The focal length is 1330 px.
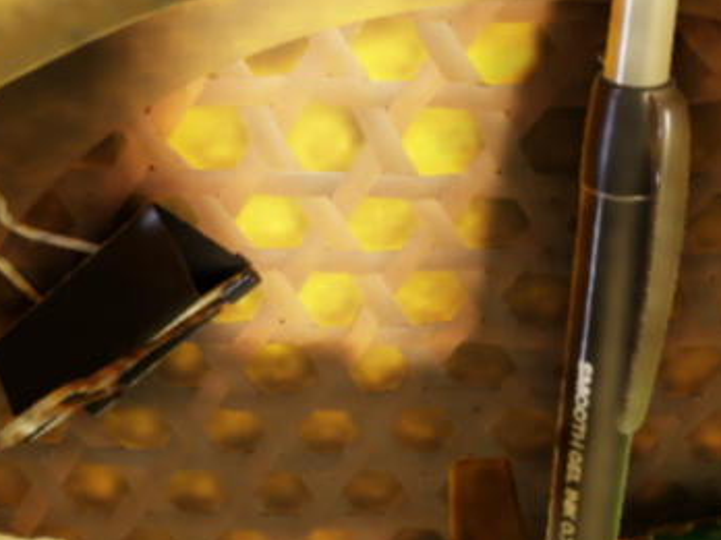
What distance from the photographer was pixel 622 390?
0.17m

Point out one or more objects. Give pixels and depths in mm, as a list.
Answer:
- black binder clip (112, 325): 170 mm
- black gel pen (612, 346): 167 mm

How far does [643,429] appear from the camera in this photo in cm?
20.4

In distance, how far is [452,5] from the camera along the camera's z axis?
161 mm

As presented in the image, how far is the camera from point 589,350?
0.17m

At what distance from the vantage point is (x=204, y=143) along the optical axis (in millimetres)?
171

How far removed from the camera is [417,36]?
164 mm

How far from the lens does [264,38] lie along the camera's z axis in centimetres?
16.1

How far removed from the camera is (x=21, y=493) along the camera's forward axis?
0.673ft
